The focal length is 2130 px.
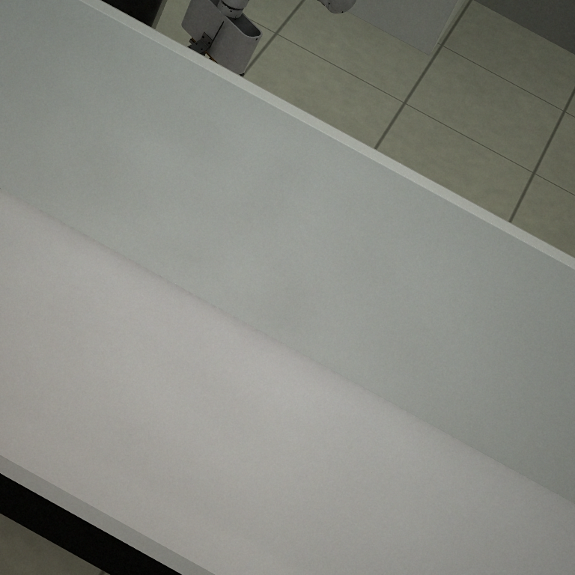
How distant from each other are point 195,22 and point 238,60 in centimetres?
11.8

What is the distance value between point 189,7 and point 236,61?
0.474 feet

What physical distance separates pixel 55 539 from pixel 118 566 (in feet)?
0.432

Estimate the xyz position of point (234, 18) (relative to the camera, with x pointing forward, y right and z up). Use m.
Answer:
(3.842, -0.095, 0.486)

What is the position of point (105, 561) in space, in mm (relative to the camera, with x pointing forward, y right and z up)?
(4037, -345, -519)

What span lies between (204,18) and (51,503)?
95.4 cm

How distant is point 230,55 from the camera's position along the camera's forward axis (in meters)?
3.851

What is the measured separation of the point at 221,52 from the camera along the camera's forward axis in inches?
152.12

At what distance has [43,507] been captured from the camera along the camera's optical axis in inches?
158.30

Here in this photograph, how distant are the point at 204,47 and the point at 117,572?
100.7 cm

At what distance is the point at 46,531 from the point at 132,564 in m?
0.177

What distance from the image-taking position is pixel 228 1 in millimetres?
3823

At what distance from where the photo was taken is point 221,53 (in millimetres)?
3866

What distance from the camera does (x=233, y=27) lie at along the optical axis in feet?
12.558

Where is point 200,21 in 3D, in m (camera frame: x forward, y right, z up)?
(3.886, -0.159, 0.486)

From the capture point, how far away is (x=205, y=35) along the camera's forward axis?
3.880 meters

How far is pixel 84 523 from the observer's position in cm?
400.7

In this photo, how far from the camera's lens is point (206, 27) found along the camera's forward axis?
12.723 feet
